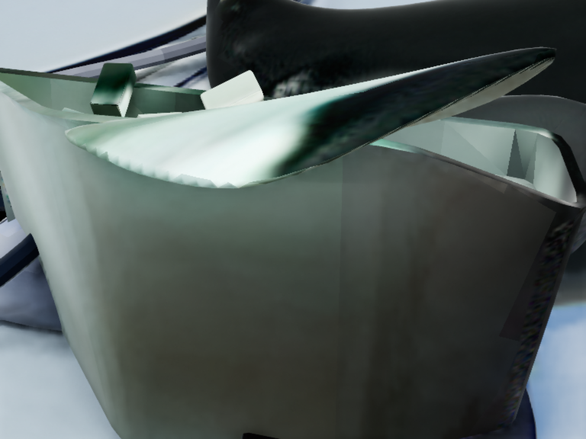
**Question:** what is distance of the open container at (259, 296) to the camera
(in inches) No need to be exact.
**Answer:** 10

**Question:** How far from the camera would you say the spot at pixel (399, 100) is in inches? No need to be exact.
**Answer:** 7

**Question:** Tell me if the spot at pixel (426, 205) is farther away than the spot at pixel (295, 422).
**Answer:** No

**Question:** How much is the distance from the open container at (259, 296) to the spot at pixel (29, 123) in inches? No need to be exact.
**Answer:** 3

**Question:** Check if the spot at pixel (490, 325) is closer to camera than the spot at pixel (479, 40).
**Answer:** Yes

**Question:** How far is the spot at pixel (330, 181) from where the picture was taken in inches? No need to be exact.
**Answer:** 9

